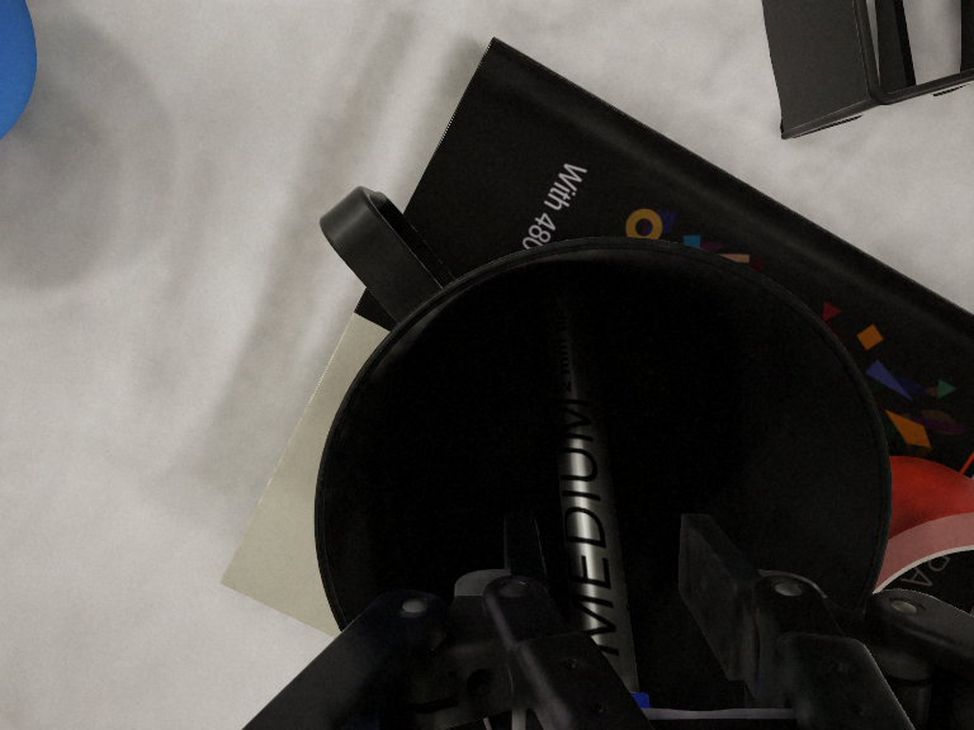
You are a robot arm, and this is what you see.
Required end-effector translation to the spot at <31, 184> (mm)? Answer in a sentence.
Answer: Relative to the jaws and in their own frame, the spot at <31, 184> is 198 millimeters to the left, 98 millimeters up and 91 millimeters forward.
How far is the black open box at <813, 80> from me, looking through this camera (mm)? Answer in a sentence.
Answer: In this image, the depth of the black open box is roughly 209 millimeters.
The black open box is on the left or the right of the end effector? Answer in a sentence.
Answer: In the photo, the black open box is found to the right of the gripper.
